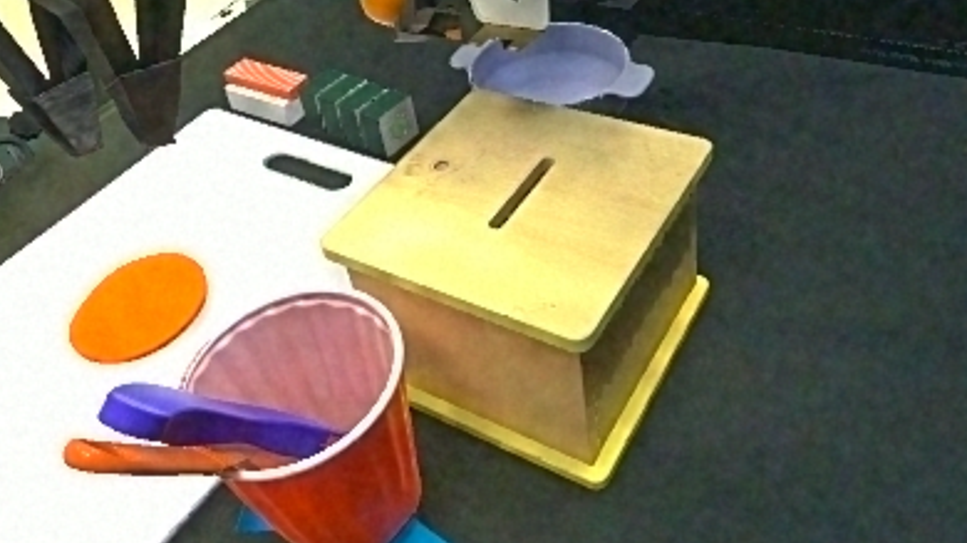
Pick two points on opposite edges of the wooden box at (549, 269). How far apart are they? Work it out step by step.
True span: about 19.1 cm
Opposite edges: (372, 188), (686, 332)
Span in pixels = sqrt((686 - 372)^2 + (332 - 188)^2) = 345 px
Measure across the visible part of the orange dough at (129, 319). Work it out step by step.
True span: about 8.9 cm
Opposite edges: (89, 360), (192, 257)
Span in pixels = sqrt((192 - 89)^2 + (360 - 257)^2) = 146 px
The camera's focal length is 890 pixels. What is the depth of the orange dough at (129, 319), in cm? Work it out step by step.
Distance = focal length * true span / span in pixels = 890 * 8.9 / 146 = 54.3 cm
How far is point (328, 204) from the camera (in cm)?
63.3
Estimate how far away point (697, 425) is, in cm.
45.5
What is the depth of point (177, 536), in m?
0.446
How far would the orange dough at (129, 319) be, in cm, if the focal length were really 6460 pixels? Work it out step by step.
Distance = focal length * true span / span in pixels = 6460 * 8.9 / 146 = 393.8 cm
